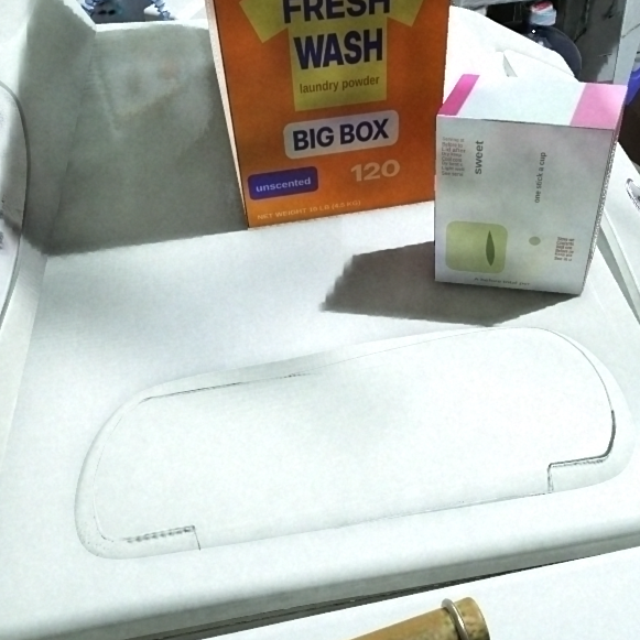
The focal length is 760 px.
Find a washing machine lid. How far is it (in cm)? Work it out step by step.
Location: (333, 468)
Edge pixels: (78, 480), (621, 391)
Size in pixels = sqrt((621 - 78)**2 + (480 - 391)**2) = 550 px
Physical size ~ 33.2 cm
Depth = focal length * physical size / size in pixels = 760 * 33.2 / 550 = 45.9 cm
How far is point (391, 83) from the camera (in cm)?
54.5
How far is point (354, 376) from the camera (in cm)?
48.9
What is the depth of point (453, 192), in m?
0.505
